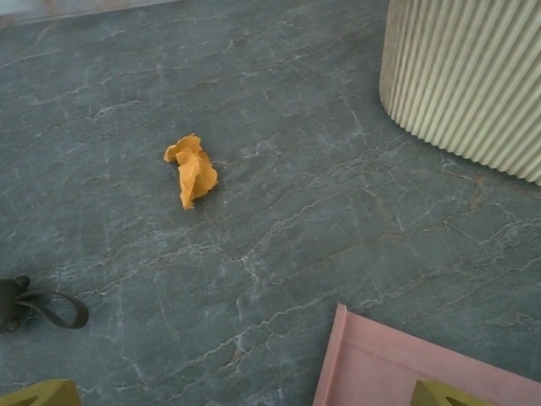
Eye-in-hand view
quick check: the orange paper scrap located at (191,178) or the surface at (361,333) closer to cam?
It's the surface at (361,333).

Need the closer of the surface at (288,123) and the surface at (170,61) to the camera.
The surface at (288,123) is the nearer one.

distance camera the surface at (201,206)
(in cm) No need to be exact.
It's about 22 centimeters away.

